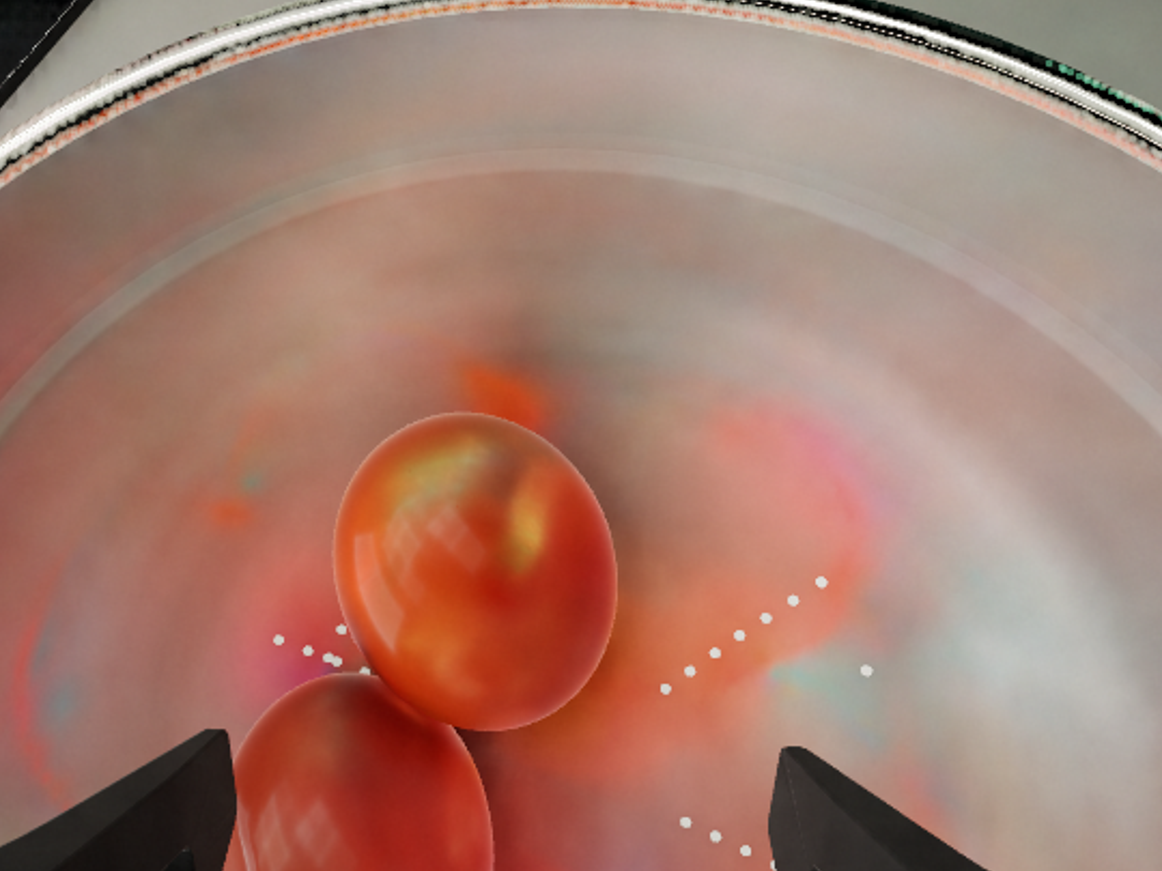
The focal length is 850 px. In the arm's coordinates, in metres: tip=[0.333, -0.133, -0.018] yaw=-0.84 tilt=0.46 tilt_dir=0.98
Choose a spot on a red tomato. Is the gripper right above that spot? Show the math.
Red tomato: pixel (513, 629)
Going straight down, the gripper lands at: (536, 702)
Error right in the picture ≈ -0.002 m
Error up in the picture ≈ 0.015 m
Picture right, in the arm's axes = (cos(yaw), sin(yaw)) = (cos(-0.84), sin(-0.84)) = (0.667, -0.745)
Picture up, in the arm's axes = (-sin(yaw), cos(yaw)) = (0.745, 0.667)
Move = error right × picture right + error up × picture up = -0.002 × (0.667, -0.745) + 0.015 × (0.745, 0.667) = (0.010, 0.011) m
Goal = tip + move = (0.333, -0.133) + (0.010, 0.011) = (0.343, -0.122) m
Distance to move = √(0.010² + 0.011²) = 0.015 m
Lined up (within 0.02 m)? 0.015 < 0.02, so yes
